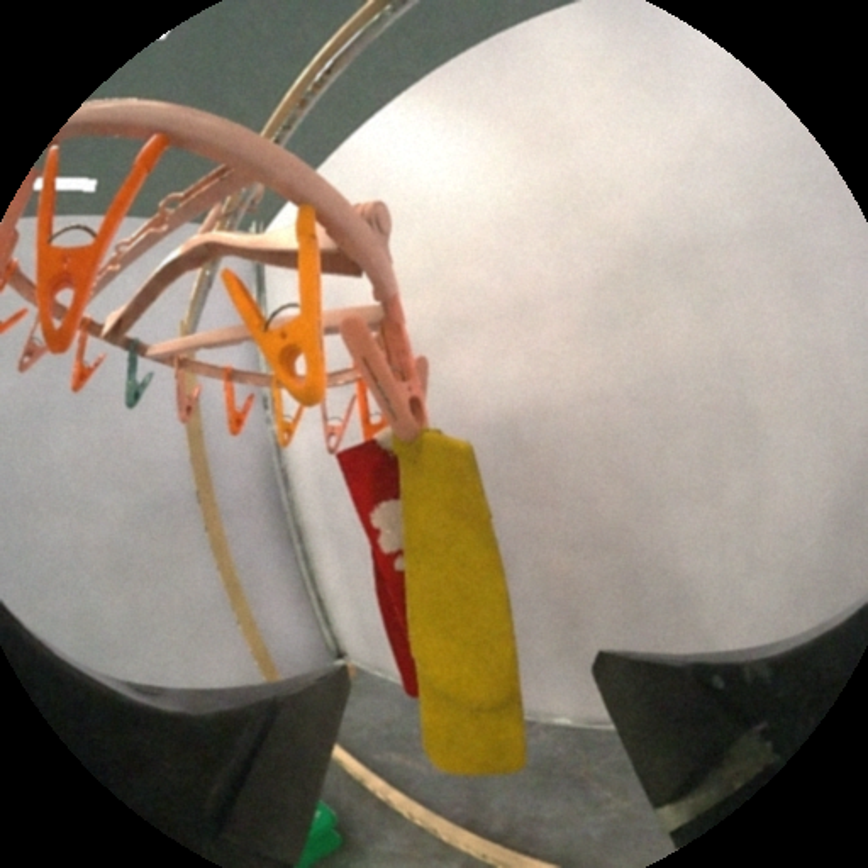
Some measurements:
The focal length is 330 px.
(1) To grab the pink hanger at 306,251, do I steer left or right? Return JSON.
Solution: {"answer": "left"}
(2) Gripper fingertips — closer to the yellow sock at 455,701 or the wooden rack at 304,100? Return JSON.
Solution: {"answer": "yellow sock"}
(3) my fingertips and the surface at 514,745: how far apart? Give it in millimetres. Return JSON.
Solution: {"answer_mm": 132}
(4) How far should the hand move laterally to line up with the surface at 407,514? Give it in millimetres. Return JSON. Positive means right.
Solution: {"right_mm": -26}
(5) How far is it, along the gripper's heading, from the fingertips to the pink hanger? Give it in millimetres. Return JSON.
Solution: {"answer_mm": 28}
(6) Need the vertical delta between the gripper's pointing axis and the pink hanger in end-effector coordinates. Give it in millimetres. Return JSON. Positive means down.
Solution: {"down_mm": -126}
